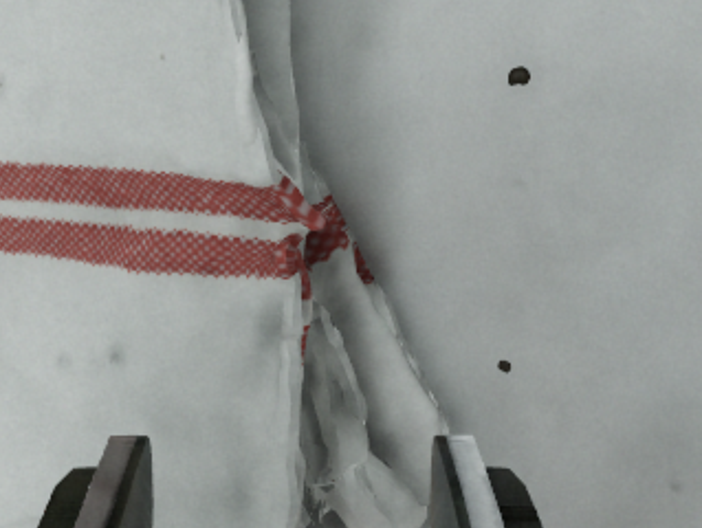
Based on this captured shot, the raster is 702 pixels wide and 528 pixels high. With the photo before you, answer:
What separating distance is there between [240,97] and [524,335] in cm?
9.6

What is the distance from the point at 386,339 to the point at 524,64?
0.076 meters

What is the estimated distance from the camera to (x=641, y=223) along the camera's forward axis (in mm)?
235

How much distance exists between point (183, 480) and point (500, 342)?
0.270 feet

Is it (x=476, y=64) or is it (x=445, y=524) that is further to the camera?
(x=476, y=64)

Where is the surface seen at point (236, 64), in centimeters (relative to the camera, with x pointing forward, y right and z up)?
(20.0, -2.3, 3.9)

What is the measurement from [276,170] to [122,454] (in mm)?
72

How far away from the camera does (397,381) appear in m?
0.261

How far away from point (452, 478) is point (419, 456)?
0.334 feet

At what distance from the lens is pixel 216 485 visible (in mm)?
246

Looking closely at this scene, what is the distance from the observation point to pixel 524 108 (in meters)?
0.235

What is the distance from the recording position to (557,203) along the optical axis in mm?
240

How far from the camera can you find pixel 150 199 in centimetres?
23.3

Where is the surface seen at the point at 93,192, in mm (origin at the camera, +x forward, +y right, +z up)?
(241, -61, 17)

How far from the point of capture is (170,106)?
21.5 centimetres

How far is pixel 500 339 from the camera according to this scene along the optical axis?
0.257m

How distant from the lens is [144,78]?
0.706ft

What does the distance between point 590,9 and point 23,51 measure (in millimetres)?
129

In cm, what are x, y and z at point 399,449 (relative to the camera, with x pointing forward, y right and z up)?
(26.7, 1.2, -4.6)
